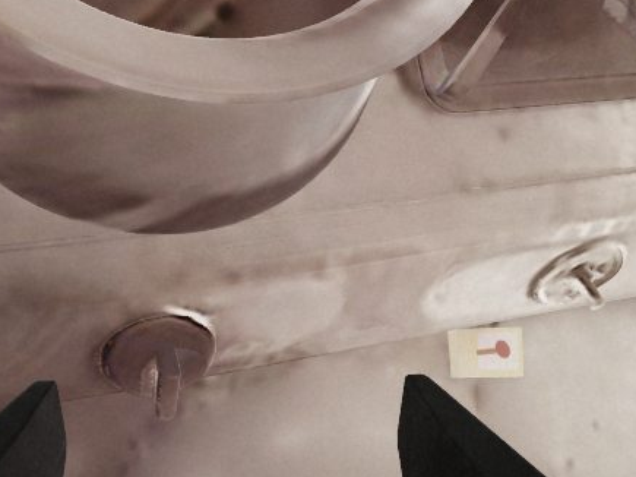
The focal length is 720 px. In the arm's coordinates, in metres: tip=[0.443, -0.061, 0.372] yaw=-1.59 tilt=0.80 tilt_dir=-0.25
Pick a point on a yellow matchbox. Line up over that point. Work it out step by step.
Yellow matchbox: pixel (494, 350)
Spot straight below the gripper: (110, 402)
Gap right in the picture ≈ 0.241 m
Gap up in the picture ≈ 0.028 m
Picture right, in the arm's axes = (cos(yaw), sin(yaw)) = (cos(-1.59), sin(-1.59)) = (-0.019, -1.000)
Picture up, in the arm's axes = (-sin(yaw), cos(yaw)) = (1.000, -0.019)
Move = gap right × picture right + gap up × picture up = 0.241 × (-0.019, -1.000) + 0.028 × (1.000, -0.019) = (0.023, -0.242) m
Goal = tip + move = (0.443, -0.061) + (0.023, -0.242) = (0.466, -0.303) m
Distance to move = √(0.023² + (-0.242)²) = 0.243 m
Lined up before the move (within 0.02 m)? 0.243 ≥ 0.02, so no
